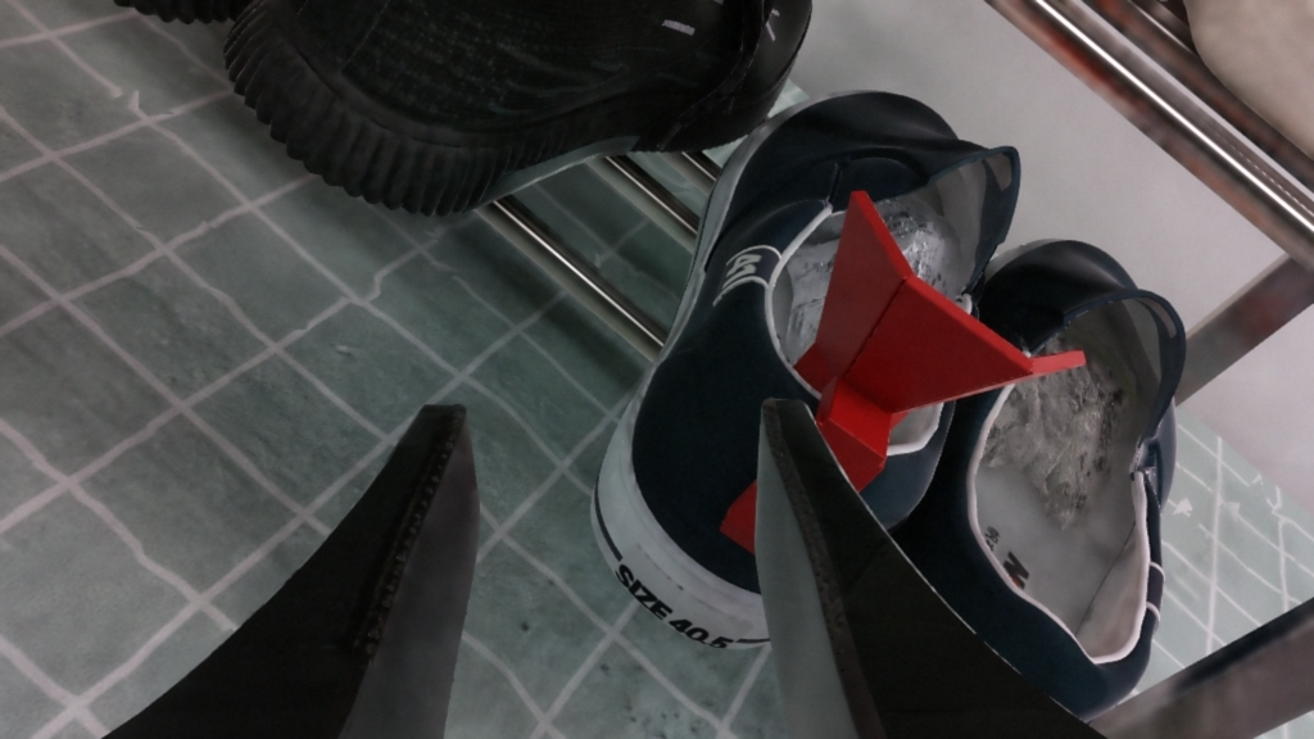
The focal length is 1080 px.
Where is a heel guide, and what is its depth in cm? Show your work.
Location: (887, 370)
Opposite edges: (847, 207), (955, 398)
Size in the image = √((955 − 847)² + (398 − 207)²) = 219 px
Real size ≈ 4.2 cm
Distance = focal length × real size ÷ size in the image = 1080 × 4.2 ÷ 219 = 20.7 cm
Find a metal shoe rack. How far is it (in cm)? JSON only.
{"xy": [1231, 322], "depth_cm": 43.1}
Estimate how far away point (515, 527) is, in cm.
34.4
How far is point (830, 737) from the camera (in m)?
0.103
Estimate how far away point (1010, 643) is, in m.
0.218
